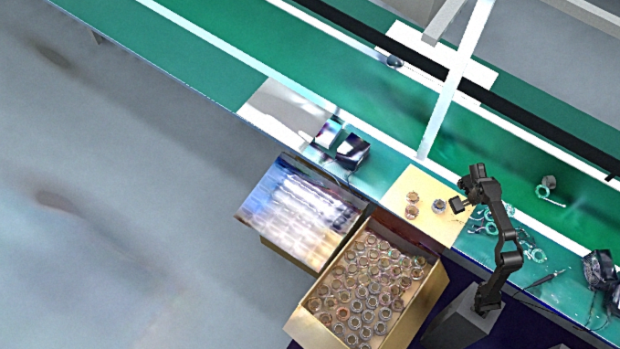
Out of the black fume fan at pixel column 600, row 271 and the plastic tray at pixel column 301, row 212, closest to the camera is the black fume fan.
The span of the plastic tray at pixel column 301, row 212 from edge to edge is 0.45 m.
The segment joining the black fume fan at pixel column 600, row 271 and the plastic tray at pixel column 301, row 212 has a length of 1.20 m.
